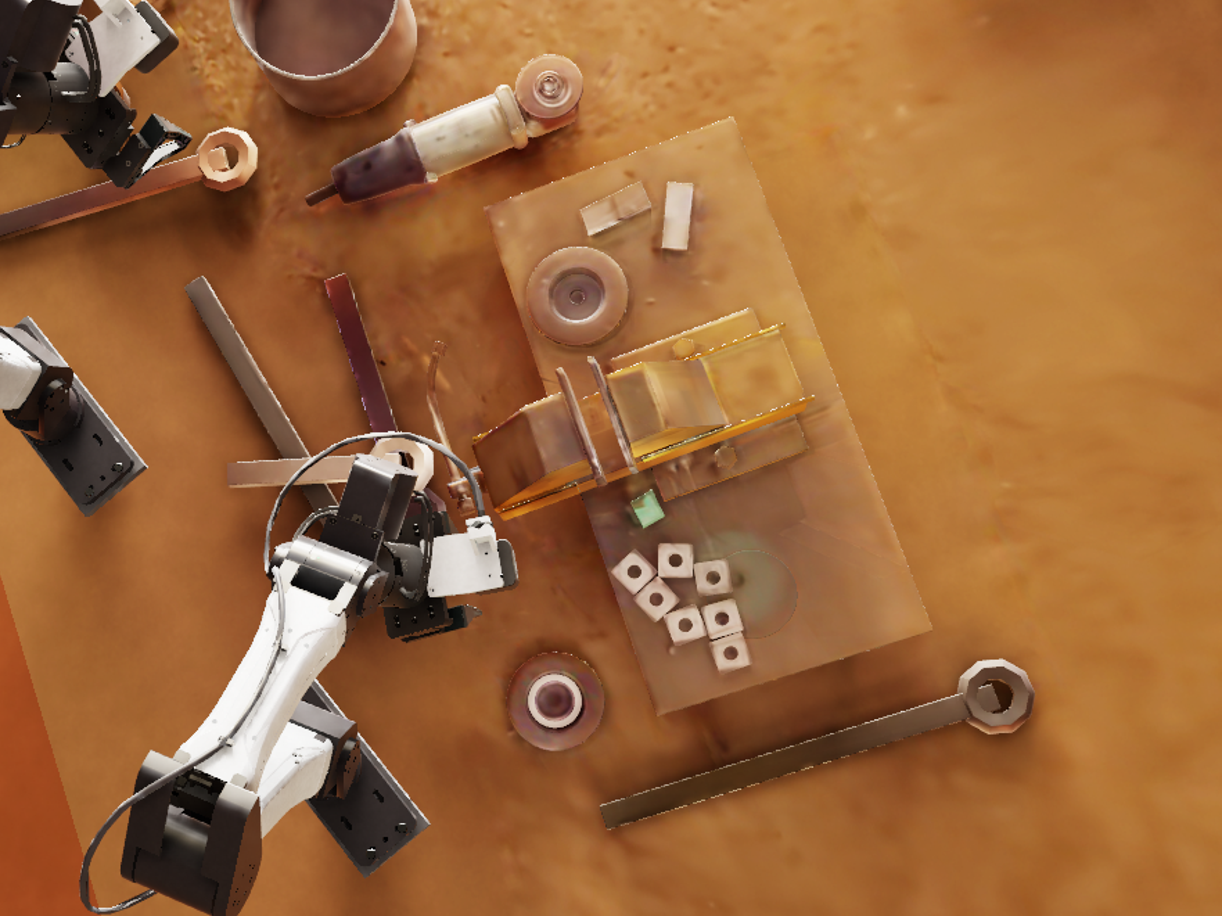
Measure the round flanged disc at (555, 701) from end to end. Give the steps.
Physical span ~ 9.9 cm
Edge pixels: (520, 666), (590, 736)
Span in pixels = sqrt((590 - 520)**2 + (736 - 666)**2) = 99 px
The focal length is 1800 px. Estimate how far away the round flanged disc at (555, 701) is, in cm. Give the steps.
Depth = focal length * physical span / span in pixels = 1800 * 9.9 / 99 = 180.0 cm
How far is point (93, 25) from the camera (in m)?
1.45
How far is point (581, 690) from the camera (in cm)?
182.2
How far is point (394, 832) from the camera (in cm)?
170.2
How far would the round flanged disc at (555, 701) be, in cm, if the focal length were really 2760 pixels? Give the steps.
Depth = focal length * physical span / span in pixels = 2760 * 9.9 / 99 = 276.0 cm
